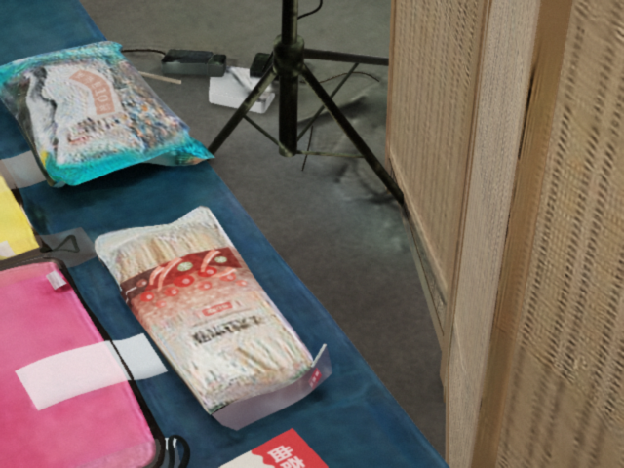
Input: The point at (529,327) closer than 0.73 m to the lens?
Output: no
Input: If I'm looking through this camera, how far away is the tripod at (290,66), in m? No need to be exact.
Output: 2.3
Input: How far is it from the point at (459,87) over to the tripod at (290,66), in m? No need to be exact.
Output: 0.4
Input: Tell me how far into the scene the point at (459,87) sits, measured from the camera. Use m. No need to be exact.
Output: 2.0
